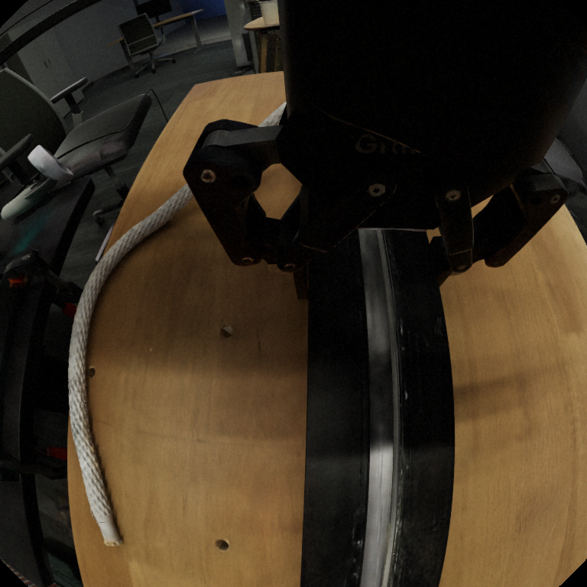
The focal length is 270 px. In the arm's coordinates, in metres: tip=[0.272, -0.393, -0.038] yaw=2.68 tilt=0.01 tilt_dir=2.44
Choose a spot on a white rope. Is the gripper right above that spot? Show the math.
White rope: pixel (92, 475)
Where the gripper would land: (355, 308)
Offset right in the picture ≈ -0.196 m
Offset up in the picture ≈ -0.148 m
Picture right, in the arm's axes = (cos(yaw), sin(yaw)) = (cos(2.68), sin(2.68)) = (-0.895, 0.445)
Picture up, in the arm's axes = (-sin(yaw), cos(yaw)) = (-0.445, -0.895)
Move = offset right × picture right + offset up × picture up = -0.196 × (-0.895, 0.445) + (-0.148) × (-0.445, -0.895) = (0.241, 0.045) m
New position = tip + move = (0.272, -0.393) + (0.241, 0.045) = (0.513, -0.348) m
Distance to move = √(0.241² + 0.045²) = 0.245 m
Lined up (within 0.02 m)? 0.245 ≥ 0.02, so no
